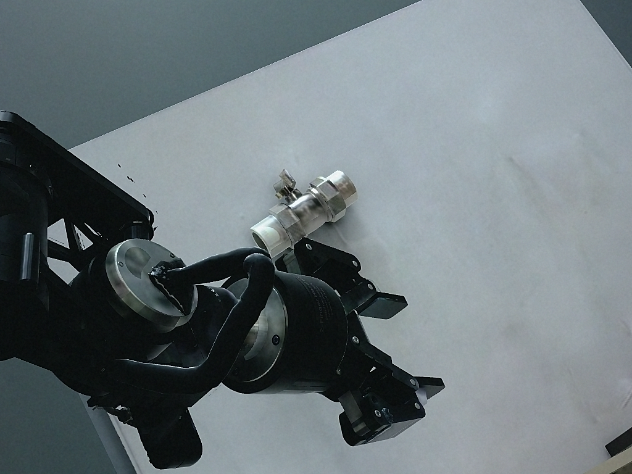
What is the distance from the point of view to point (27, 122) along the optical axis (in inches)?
20.28

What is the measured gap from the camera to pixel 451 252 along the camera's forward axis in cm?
95.9

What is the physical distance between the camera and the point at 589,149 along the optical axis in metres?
1.015

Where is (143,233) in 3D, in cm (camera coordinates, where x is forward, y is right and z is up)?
(56.3, -9.1, 0.2)

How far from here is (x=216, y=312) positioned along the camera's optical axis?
1.920 feet

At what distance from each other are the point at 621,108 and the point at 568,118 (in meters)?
0.056

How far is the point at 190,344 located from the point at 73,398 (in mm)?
1095

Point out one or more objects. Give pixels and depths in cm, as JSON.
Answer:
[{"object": "silver metal valve", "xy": [304, 218], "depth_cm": 92.3}]

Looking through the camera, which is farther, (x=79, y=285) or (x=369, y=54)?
(x=369, y=54)

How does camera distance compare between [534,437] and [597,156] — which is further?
[597,156]

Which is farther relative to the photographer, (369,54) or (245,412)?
(369,54)

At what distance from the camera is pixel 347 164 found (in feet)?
3.240

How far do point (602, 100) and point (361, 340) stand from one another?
48.3 cm

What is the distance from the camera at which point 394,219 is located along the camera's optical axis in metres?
0.968

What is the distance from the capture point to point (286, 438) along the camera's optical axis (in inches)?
34.61

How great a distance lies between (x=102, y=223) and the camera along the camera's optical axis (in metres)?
0.563

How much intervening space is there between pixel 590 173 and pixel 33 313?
66.9 cm

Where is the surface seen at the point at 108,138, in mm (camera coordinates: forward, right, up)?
(978, -190, 90)
